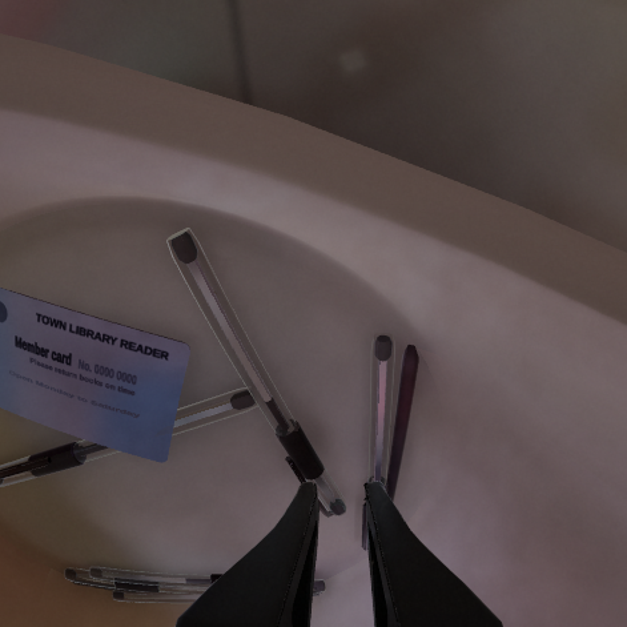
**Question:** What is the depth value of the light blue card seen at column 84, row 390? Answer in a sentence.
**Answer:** I'd say 12.3 centimetres.

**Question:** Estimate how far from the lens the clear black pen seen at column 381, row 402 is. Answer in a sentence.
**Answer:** That's 14.3 centimetres.

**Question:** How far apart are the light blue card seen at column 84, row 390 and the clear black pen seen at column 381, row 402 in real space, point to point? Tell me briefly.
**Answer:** Approximately 11.2 centimetres.

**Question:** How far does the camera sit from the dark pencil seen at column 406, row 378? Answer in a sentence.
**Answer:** Its depth is about 14.3 centimetres.

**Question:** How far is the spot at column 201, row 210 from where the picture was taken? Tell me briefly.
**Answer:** Close to 10.2 centimetres.

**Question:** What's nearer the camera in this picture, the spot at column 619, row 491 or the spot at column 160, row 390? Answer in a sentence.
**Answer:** The nearer one is the spot at column 619, row 491.

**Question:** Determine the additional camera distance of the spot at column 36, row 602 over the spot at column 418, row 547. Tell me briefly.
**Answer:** Roughly 7.8 centimetres.

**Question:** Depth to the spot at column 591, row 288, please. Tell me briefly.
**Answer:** Close to 2.0 centimetres.

